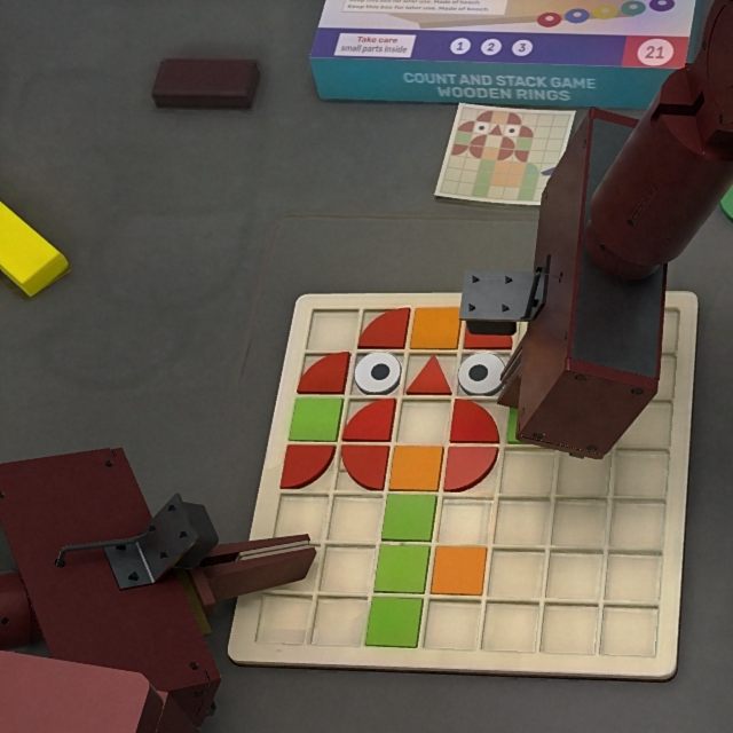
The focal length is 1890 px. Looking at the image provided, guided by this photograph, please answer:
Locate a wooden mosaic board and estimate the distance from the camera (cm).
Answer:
[559,530], 95.2 cm

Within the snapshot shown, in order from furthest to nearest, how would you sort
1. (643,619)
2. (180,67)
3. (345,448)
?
(180,67), (345,448), (643,619)

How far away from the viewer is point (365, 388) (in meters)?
1.014

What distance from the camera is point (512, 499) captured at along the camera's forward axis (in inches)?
38.01

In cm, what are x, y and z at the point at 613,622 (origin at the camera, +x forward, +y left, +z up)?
(92.1, -12.0, -12.5)

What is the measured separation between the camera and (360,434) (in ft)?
3.280

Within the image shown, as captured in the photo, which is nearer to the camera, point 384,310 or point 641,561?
point 641,561

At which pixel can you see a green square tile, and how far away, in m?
(391, 616), 0.942 m

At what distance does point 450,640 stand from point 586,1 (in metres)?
0.386

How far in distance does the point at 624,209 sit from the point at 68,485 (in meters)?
0.309

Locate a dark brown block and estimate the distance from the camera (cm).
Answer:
(218, 84), 113.7 cm

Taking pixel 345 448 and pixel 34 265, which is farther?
pixel 34 265

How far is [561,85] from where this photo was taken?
1.079 meters

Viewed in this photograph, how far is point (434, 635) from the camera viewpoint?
0.937m

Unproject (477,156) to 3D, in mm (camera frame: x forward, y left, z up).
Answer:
(1085, -63, 120)

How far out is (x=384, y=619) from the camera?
942 millimetres

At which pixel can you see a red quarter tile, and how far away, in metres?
(323, 375), 1.024 metres

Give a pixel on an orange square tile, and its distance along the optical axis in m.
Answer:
(427, 469), 0.981 m

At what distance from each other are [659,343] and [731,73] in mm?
147

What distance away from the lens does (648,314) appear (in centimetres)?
83.4

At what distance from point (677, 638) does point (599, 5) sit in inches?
14.99

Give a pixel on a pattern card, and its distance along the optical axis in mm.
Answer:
(523, 162), 1076 mm

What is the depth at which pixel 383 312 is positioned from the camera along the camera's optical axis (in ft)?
3.419
